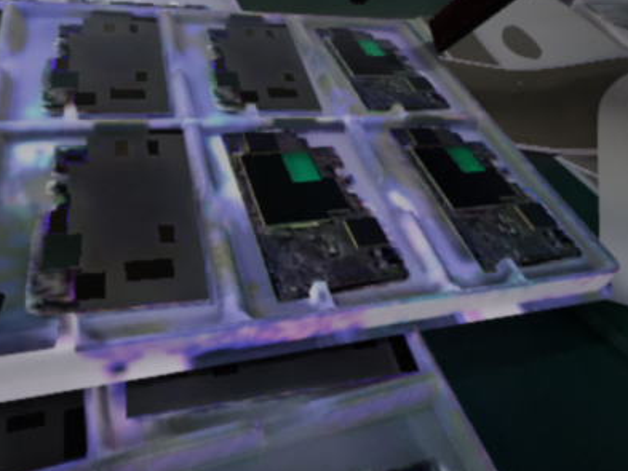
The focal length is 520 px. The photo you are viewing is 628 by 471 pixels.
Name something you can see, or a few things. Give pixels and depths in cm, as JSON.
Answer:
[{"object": "circuit board", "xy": [253, 63], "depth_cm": 28.0}, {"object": "white tray", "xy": [133, 454], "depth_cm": 14.1}]

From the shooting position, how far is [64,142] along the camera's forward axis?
0.693ft

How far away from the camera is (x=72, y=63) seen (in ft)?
0.808

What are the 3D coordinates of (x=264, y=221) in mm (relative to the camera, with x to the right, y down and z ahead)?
(-19, -6, 199)

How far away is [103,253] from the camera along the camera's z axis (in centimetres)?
17.3

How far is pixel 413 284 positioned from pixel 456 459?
0.196 ft

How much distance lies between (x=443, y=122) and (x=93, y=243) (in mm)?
185

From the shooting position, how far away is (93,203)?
188mm

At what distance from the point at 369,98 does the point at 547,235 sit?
0.380ft

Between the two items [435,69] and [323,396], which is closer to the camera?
[323,396]

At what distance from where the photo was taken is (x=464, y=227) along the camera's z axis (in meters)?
0.221

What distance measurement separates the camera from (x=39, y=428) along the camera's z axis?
14.5 cm

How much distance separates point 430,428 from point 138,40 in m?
0.235

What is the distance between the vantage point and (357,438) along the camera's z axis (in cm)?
16.4

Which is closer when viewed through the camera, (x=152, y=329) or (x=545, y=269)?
(x=152, y=329)

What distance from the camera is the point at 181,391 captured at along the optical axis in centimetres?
16.0

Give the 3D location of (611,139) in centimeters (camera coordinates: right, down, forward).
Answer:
(18.7, -6.1, 32.7)

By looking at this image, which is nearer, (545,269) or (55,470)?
(55,470)
